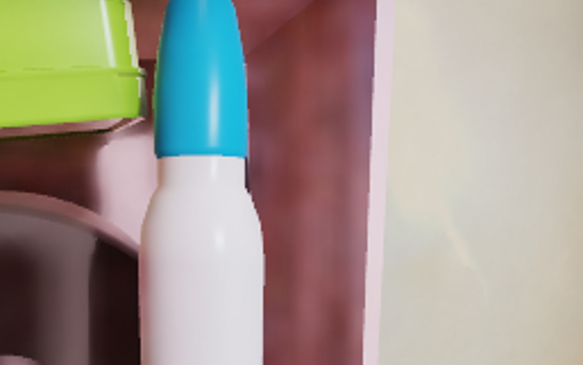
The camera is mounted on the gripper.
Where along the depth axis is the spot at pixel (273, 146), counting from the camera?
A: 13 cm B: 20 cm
A
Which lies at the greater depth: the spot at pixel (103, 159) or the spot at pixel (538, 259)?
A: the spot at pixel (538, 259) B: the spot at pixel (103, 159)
A
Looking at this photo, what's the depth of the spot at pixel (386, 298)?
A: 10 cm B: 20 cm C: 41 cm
B
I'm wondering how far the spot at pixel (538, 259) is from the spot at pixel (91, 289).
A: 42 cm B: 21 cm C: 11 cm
B
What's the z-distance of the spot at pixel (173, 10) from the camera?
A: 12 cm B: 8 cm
B
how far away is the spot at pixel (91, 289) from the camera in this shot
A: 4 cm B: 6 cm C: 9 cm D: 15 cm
C
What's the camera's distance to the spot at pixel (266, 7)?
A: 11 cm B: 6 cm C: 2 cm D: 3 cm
A
